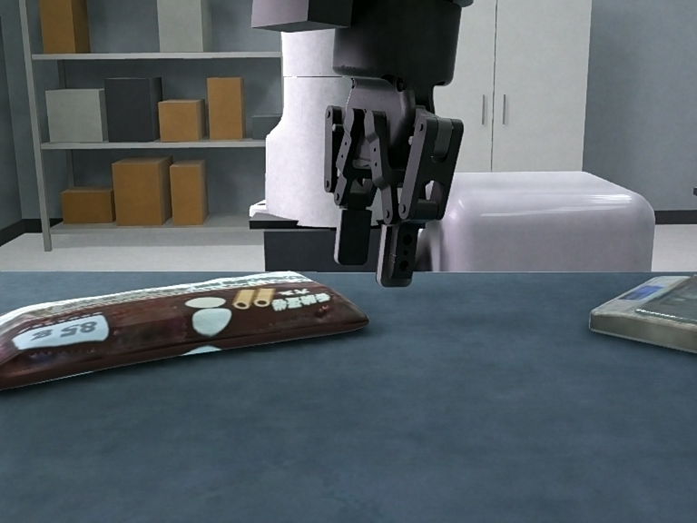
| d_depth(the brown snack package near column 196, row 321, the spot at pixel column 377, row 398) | 0.061 m. |
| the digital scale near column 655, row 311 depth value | 0.442 m. |
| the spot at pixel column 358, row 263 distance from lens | 0.544 m. |
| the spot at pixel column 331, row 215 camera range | 0.765 m. |
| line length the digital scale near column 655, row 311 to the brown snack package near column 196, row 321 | 0.251 m. |
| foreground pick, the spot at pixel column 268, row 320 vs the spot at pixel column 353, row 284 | The spot at pixel column 268, row 320. |
